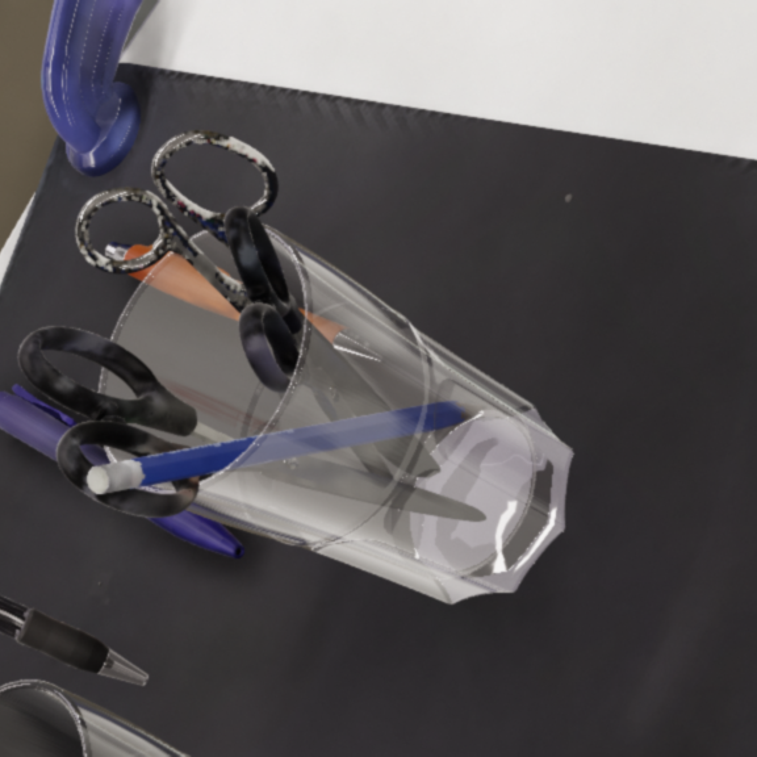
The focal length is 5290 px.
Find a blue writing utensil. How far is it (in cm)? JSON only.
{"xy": [176, 468], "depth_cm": 136.4}
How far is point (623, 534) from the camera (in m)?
1.44
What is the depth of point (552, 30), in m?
1.54
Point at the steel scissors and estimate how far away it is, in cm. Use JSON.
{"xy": [180, 242], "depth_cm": 140.5}
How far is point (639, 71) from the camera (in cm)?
150.8
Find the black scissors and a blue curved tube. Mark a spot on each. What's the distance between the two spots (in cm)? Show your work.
Black scissors: pixel (103, 413), depth: about 137.8 cm
Blue curved tube: pixel (80, 108), depth: about 164.6 cm
Offset in the image plane: about 9.6 cm
Depth offset = 164.6 - 137.8 = 26.8 cm
Straight-line distance = sqrt(offset in the image plane^2 + depth offset^2) = sqrt(9.6^2 + 26.8^2) = 28.5 cm
